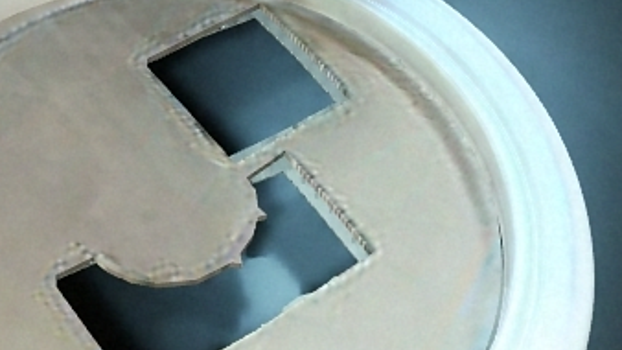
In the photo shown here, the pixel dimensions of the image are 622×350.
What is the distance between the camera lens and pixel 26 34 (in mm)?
325

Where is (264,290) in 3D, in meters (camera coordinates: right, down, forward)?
(-0.010, 0.026, 0.309)

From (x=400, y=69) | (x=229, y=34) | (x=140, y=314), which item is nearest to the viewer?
(x=140, y=314)

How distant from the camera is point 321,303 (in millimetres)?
287

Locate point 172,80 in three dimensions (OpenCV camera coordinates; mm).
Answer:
(-35, -24, 344)

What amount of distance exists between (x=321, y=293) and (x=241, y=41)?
0.089 metres

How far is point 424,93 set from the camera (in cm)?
32.4

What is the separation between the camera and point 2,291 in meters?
0.282

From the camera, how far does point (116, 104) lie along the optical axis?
1.032ft

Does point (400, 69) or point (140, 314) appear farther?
point (400, 69)

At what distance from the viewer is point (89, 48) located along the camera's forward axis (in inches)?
12.75

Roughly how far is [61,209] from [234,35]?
3.15 inches

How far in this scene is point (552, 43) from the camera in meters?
0.361

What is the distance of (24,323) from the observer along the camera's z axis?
278 mm

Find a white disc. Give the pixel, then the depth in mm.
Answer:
[32,163], 303 mm

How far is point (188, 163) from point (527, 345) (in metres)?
0.084

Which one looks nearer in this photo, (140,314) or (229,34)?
(140,314)
